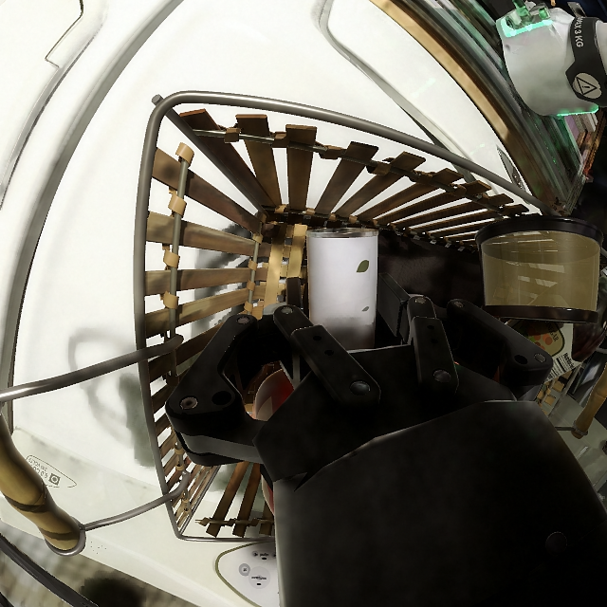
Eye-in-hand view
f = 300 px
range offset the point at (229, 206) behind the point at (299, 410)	4 cm
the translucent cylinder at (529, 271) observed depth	11 cm
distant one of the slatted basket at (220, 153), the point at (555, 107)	The point at (555, 107)
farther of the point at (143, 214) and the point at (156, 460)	The point at (156, 460)
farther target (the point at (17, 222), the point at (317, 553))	The point at (17, 222)
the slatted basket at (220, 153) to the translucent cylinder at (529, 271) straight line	15 cm
